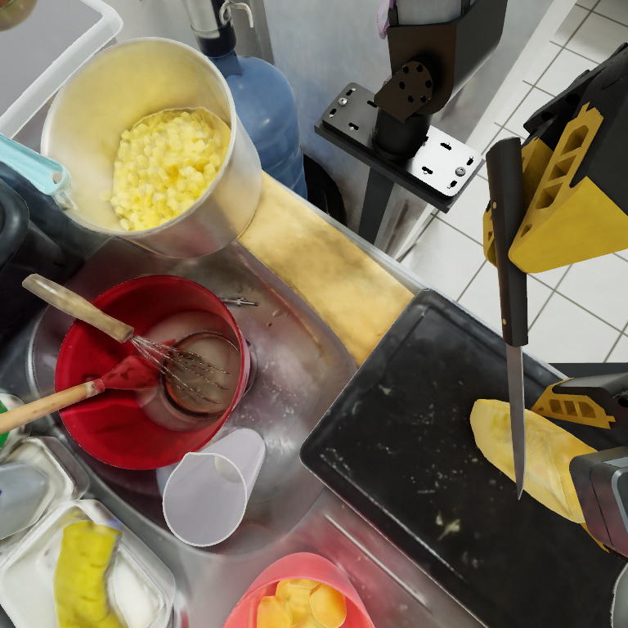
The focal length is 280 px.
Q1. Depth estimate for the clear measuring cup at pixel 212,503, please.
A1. 33.9 centimetres.

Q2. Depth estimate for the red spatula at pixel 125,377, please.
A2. 36.3 centimetres.

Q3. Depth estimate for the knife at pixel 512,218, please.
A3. 13.1 centimetres.

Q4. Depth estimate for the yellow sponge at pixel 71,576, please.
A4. 26.6 centimetres.

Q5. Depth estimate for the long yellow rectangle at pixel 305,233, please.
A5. 35.4 centimetres.

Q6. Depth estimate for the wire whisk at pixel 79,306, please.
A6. 31.1 centimetres.

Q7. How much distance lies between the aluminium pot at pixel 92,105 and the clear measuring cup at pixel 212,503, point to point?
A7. 48.7 centimetres.

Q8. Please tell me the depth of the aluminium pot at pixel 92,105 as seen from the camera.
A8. 32.0 centimetres.

